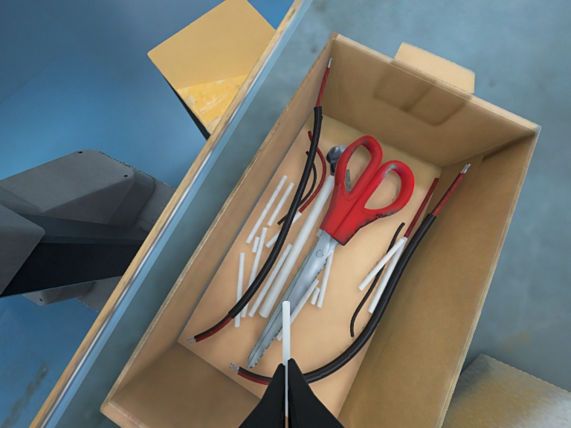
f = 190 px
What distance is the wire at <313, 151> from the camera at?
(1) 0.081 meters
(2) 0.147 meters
(2)
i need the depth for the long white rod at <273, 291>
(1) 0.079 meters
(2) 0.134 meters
(2)
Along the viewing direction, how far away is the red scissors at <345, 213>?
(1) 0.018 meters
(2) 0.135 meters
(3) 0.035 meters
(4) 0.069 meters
(2)
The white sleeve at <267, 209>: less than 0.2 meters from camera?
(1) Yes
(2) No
(1)
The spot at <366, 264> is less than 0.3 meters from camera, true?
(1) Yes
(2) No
(1)
